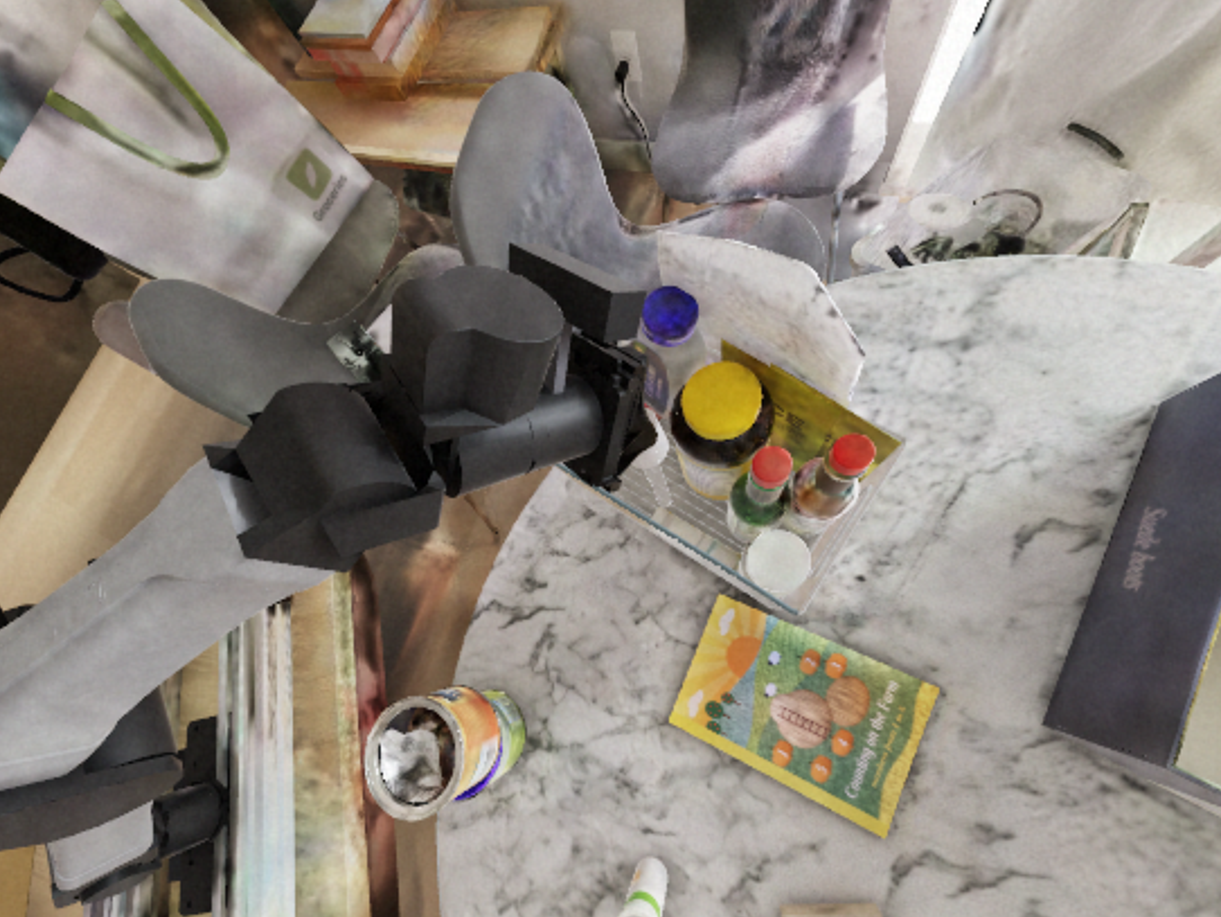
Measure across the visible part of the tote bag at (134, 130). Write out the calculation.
Real span ≈ 46.5 cm
Endpoints: (63, 229), (216, 20)
Span in the image = √((216 − 63)² + (229 − 20)²) = 259 px
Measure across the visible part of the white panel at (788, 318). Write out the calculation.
Real span ≈ 14.6 cm
Endpoints: (658, 262), (864, 352)
Span in the image = √((864 − 658)² + (352 − 262)²) = 225 px
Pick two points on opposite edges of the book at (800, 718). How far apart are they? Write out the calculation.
Real span ≈ 13.0 cm
Endpoints: (774, 779), (834, 642)
Span in the image = √((834 − 774)² + (779 − 642)²) = 150 px
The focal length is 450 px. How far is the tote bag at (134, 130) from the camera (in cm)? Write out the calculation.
Distance from the camera = focal length × real span ÷ span in the image = 450 × 46.5 ÷ 259 = 80.8 cm
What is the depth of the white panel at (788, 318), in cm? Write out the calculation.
Distance from the camera = focal length × real span ÷ span in the image = 450 × 14.6 ÷ 225 = 29.2 cm
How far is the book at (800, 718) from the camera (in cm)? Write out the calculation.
Distance from the camera = focal length × real span ÷ span in the image = 450 × 13.0 ÷ 150 = 39.0 cm
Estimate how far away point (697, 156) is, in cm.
92.3
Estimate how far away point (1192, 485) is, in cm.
32.8
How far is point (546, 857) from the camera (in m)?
0.429
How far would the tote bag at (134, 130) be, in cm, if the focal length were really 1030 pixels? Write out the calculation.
Distance from the camera = focal length × real span ÷ span in the image = 1030 × 46.5 ÷ 259 = 184.9 cm
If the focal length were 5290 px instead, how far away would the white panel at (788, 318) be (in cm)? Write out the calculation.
Distance from the camera = focal length × real span ÷ span in the image = 5290 × 14.6 ÷ 225 = 343.3 cm
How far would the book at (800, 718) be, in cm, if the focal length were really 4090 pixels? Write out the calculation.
Distance from the camera = focal length × real span ÷ span in the image = 4090 × 13.0 ÷ 150 = 354.5 cm
